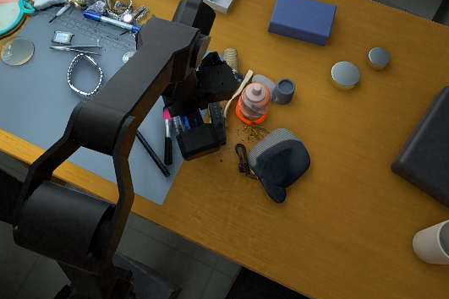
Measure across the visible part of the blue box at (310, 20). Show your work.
Real size ≈ 11.9 cm
Edges: (273, 11), (332, 26)
Size in pixels = √((332 − 273)² + (26 − 11)²) = 61 px
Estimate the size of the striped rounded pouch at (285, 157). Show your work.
Real size ≈ 10.3 cm
Edges: (260, 182), (301, 142)
Size in pixels = √((301 − 260)² + (182 − 142)²) = 57 px
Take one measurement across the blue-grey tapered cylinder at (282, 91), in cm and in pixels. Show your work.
Real size ≈ 5.1 cm
Edges: (279, 104), (286, 78)
Size in pixels = √((286 − 279)² + (104 − 78)²) = 27 px
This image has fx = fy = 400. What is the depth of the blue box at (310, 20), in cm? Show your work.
Distance = focal length × real size ÷ size in pixels = 400 × 11.9 ÷ 61 = 78.0 cm
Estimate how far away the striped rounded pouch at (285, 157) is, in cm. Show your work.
Distance = focal length × real size ÷ size in pixels = 400 × 10.3 ÷ 57 = 72.3 cm
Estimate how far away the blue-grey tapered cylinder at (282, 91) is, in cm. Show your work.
Distance = focal length × real size ÷ size in pixels = 400 × 5.1 ÷ 27 = 75.6 cm
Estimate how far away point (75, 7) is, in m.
0.843
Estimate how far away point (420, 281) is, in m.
0.662
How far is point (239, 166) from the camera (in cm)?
72.6
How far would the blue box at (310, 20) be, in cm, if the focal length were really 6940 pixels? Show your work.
Distance = focal length × real size ÷ size in pixels = 6940 × 11.9 ÷ 61 = 1353.9 cm
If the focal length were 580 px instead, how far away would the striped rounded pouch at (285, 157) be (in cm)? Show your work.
Distance = focal length × real size ÷ size in pixels = 580 × 10.3 ÷ 57 = 104.8 cm
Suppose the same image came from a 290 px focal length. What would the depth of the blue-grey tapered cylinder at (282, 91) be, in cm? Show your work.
Distance = focal length × real size ÷ size in pixels = 290 × 5.1 ÷ 27 = 54.8 cm
